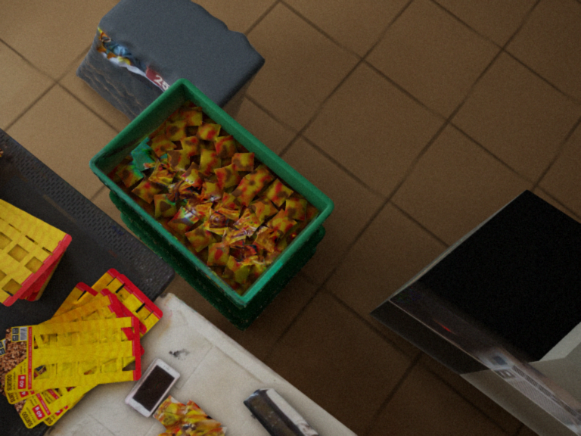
Seen from the camera, the green plastic crate located at (181, 91) lies at a depth of 2.01 m.
The range from the camera to pixel (63, 322) is 1.71 m.
The fanned yellow cards located at (15, 350) lie at a distance from the white phone located at (149, 396) of about 0.36 m.
A straight line from pixel (269, 232) to the green plastic crate located at (181, 91) would be 0.51 m long.
The camera's distance to the fanned yellow cards located at (15, 350) comes out to 1.68 m.
The image puts the white phone located at (149, 396) at a depth of 1.69 m.
